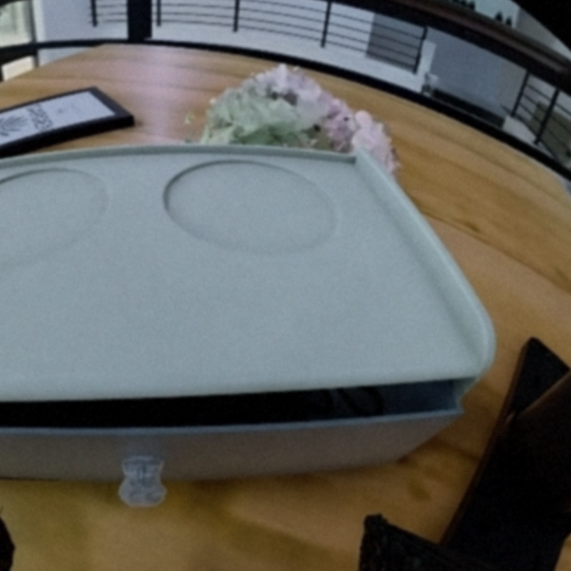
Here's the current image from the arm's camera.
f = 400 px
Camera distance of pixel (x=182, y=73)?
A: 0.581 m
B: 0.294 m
A
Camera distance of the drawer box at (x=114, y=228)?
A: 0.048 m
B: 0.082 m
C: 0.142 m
C
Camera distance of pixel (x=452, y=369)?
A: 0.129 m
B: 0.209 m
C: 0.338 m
A
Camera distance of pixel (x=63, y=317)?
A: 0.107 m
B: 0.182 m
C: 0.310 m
A
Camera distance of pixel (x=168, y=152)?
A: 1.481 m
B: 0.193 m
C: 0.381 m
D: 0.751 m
B
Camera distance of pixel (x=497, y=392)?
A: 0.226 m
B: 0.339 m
A
